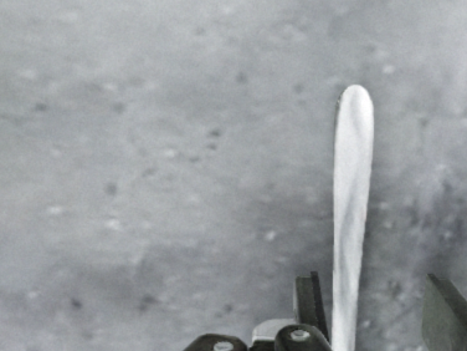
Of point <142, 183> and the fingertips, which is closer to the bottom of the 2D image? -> the fingertips
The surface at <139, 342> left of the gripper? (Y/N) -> Y
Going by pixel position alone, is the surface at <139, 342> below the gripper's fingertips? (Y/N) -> Y
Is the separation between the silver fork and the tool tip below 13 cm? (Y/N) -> Y
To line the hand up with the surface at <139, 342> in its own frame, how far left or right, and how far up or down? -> left by 7.9 cm, down by 2.0 cm
